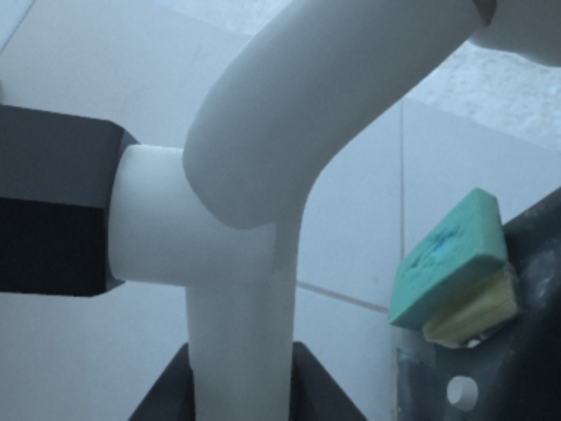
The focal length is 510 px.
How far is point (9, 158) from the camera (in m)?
0.067
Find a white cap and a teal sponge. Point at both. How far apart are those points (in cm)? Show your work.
White cap: at (468, 395), depth ≈ 39.1 cm
Teal sponge: at (437, 277), depth ≈ 39.2 cm
Gap in the image plane ≈ 9.4 cm
Depth gap = 39.2 - 39.1 = 0.1 cm
Total distance = sqrt(gap in the image plane^2 + depth gap^2) = sqrt(9.4^2 + 0.1^2) = 9.4 cm
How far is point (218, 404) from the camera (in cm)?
8.6
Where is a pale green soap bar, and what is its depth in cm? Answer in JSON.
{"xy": [503, 300], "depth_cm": 36.0}
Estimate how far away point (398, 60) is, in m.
0.060
